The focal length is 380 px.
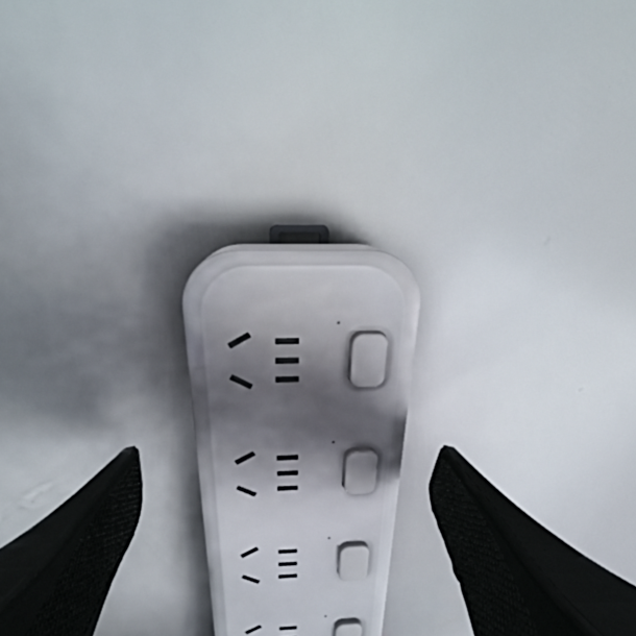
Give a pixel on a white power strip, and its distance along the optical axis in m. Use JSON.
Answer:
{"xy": [319, 352], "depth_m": 0.116}

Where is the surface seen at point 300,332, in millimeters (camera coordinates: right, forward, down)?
(-6, 114, 5)

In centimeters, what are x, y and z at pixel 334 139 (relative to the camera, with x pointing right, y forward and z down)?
(0.5, 12.6, -5.7)

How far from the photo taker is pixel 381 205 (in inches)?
5.26

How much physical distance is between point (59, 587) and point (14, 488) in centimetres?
9.6

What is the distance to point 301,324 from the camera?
11.3 cm

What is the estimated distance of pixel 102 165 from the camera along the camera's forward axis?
119 mm

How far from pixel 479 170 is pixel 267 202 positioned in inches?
2.84

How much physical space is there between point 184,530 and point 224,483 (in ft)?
0.197

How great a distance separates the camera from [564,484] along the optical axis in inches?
7.05

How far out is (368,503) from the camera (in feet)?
0.443

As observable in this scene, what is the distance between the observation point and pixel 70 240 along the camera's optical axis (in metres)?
0.124

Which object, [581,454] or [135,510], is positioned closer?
[135,510]

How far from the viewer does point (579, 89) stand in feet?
0.432

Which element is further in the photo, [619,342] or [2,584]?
[619,342]

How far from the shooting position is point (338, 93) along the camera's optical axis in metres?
0.123

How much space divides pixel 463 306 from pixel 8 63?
16.4cm
